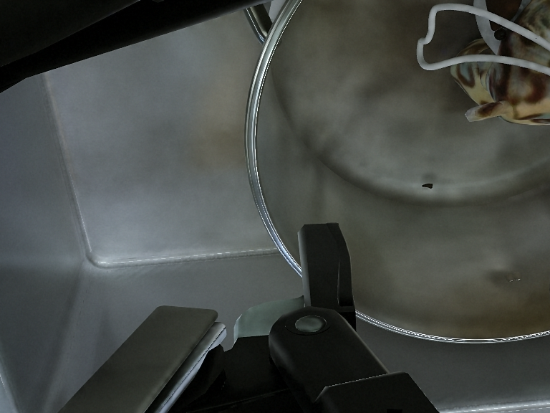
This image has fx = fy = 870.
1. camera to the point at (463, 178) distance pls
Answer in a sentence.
The picture puts the point at (463, 178) at a depth of 0.277 m.
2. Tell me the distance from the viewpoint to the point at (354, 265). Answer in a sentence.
The distance between the camera and the point at (354, 265) comes out to 0.240 m.
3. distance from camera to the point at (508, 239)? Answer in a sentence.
Judging by eye, the point at (508, 239) is 0.262 m from the camera.
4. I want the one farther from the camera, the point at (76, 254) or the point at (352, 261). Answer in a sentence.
Of the point at (76, 254) and the point at (352, 261), the more distant from the viewpoint is the point at (76, 254).
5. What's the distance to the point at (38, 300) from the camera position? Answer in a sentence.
The distance between the lens and the point at (38, 300) is 0.248 m.
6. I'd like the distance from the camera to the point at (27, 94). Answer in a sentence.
The range from the camera to the point at (27, 94) is 0.243 m.
